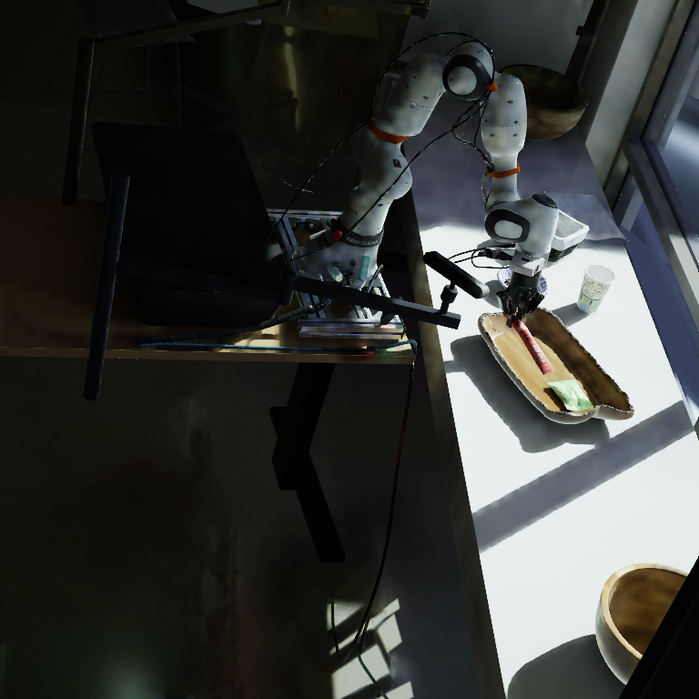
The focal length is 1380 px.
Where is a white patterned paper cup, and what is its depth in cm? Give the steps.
Position in the image: (592, 284)
Opposite edges: (579, 308), (604, 266)
Apparent size = sqrt((604 - 579)**2 + (308 - 266)**2) = 49 px
Real size ~ 13.3 cm
Distance from the camera = focal length * real size / apparent size = 1380 * 13.3 / 49 = 374.6 cm
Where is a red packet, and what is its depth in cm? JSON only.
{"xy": [525, 335], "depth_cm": 351.7}
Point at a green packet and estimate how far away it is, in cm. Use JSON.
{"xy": [573, 400], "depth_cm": 344.2}
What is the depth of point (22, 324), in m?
3.221
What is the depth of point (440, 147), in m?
4.379
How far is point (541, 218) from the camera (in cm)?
339.3
